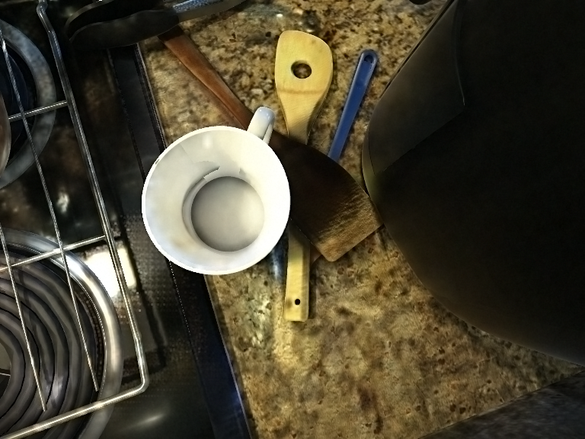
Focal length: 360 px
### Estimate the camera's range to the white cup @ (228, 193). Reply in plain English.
Looking through the camera, the white cup @ (228, 193) is about 12.4 in away.

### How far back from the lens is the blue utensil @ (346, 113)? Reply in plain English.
Along the camera's viewing axis, the blue utensil @ (346, 113) is 14.7 in out.

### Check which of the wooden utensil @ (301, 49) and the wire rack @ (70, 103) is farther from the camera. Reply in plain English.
Between the wire rack @ (70, 103) and the wooden utensil @ (301, 49), the one that lies farther from the camera is the wooden utensil.

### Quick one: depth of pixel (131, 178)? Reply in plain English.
Seen from the camera, pixel (131, 178) lies at a depth of 13.2 in.

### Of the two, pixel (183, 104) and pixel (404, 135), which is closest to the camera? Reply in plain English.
Looking at pixel (183, 104) and pixel (404, 135), what sits nearer the lens is pixel (404, 135).

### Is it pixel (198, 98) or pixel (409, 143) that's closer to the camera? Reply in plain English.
Comparing how far pixel (198, 98) and pixel (409, 143) are from the camera, the nearer is pixel (409, 143).

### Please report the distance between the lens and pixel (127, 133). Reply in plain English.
Relative to the camera, pixel (127, 133) sits at a depth of 13.3 in.

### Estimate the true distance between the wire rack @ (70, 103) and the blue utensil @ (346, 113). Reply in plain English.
Measured point to point, the wire rack @ (70, 103) and the blue utensil @ (346, 113) are 10.2 in apart.

